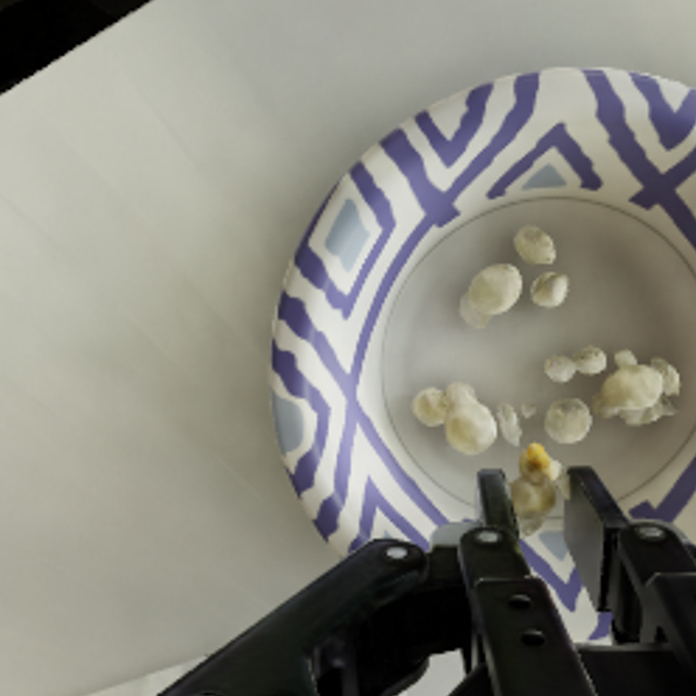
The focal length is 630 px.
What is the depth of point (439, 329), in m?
0.190
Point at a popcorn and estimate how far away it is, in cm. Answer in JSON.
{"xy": [503, 284], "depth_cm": 16.9}
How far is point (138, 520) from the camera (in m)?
0.211
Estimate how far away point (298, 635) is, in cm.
9.7
